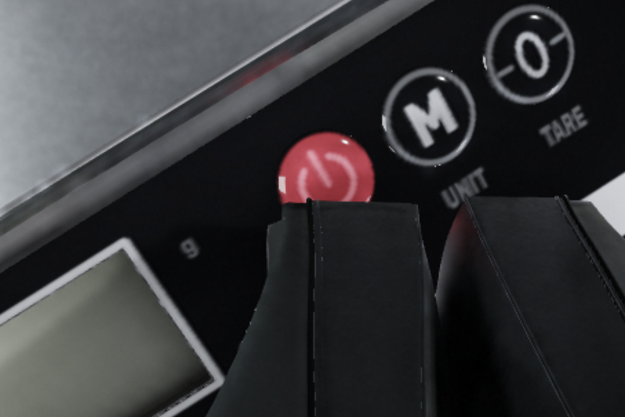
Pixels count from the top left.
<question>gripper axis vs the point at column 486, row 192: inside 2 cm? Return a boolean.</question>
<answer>True</answer>
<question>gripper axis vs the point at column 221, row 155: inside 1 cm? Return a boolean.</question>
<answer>False</answer>
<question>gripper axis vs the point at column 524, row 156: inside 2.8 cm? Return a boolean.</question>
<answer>True</answer>
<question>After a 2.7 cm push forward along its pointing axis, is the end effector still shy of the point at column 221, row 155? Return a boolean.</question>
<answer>False</answer>
